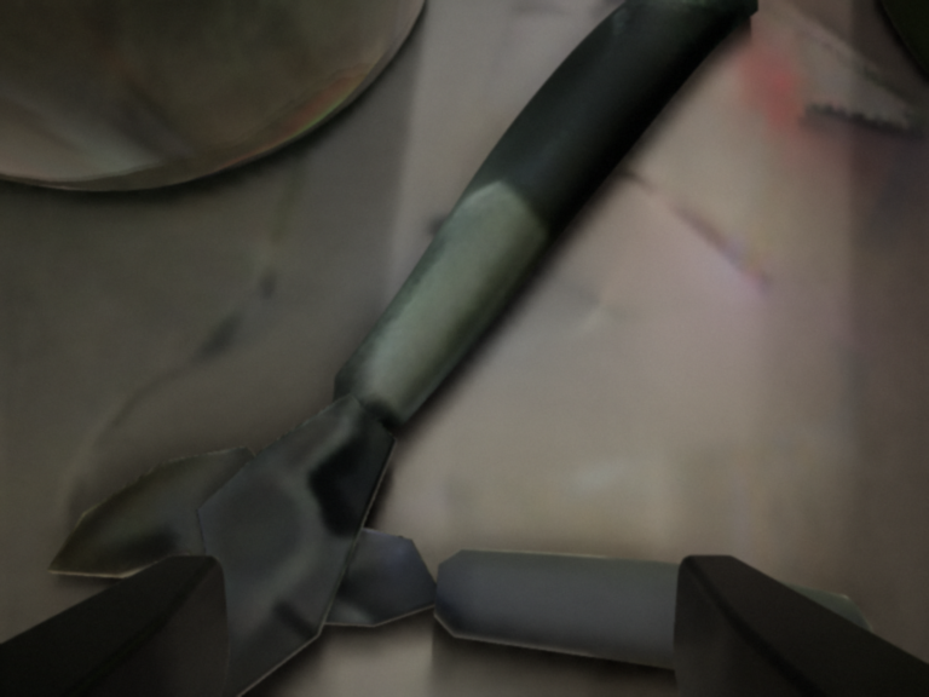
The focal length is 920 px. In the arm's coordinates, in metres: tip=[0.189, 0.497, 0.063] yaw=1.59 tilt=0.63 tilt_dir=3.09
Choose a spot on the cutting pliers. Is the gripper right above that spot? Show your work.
Cutting pliers: at (257, 520)
Where the gripper would land: (438, 640)
Offset right in the picture ~ -0.024 m
Offset up in the picture ~ 0.014 m
Picture right, in the arm's axes = (cos(yaw), sin(yaw)) = (cos(1.59), sin(1.59)) = (-0.019, 1.000)
Picture up, in the arm's axes = (-sin(yaw), cos(yaw)) = (-1.000, -0.019)
Move = offset right * picture right + offset up * picture up = -0.024 * (-0.019, 1.000) + 0.014 * (-1.000, -0.019) = (-0.014, -0.024) m
New position = tip + move = (0.189, 0.497) + (-0.014, -0.024) = (0.175, 0.473) m
Distance to move = sqrt((-0.014)**2 + (-0.024)**2) = 0.028 m
Lined up (within 0.02 m)? 0.028 >= 0.02, so no
